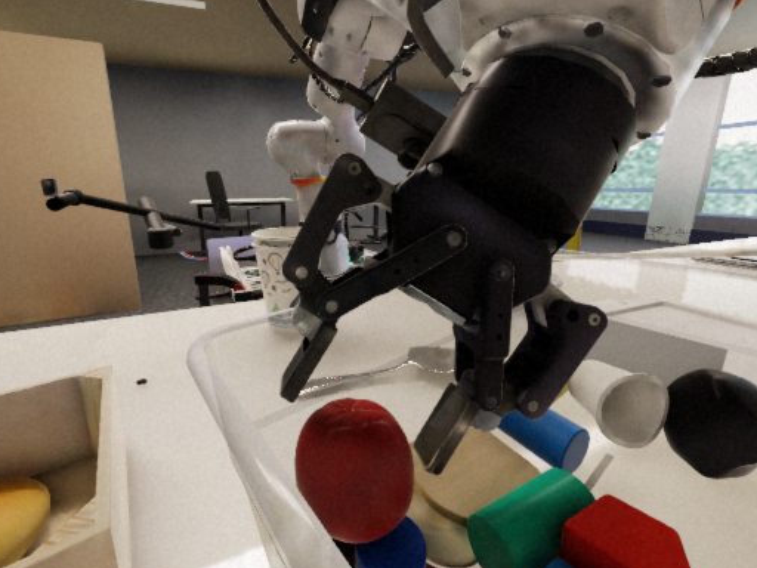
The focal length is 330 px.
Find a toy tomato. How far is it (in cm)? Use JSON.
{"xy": [345, 471], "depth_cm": 12.6}
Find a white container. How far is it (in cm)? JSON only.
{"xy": [629, 425], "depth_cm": 23.4}
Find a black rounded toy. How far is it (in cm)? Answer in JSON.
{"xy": [728, 417], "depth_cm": 18.7}
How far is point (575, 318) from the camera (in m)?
0.146
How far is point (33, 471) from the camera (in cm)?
20.5
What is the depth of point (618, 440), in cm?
22.1
